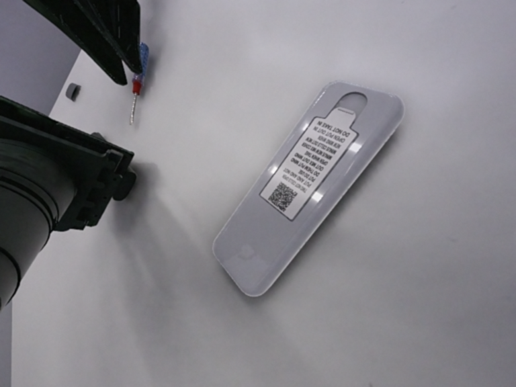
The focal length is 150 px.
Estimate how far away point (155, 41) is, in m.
0.24
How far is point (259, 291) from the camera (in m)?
0.09
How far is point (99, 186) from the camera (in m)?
0.14
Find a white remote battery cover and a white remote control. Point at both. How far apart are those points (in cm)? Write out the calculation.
White remote battery cover: pixel (302, 169), depth ≈ 8.4 cm
White remote control: pixel (280, 238), depth ≈ 8.3 cm
Gap across the image ≈ 3.9 cm
Depth gap = 8.4 - 8.3 = 0.1 cm
Total distance = √(gap across the image² + depth gap²) = √(3.9² + 0.1²) = 3.9 cm
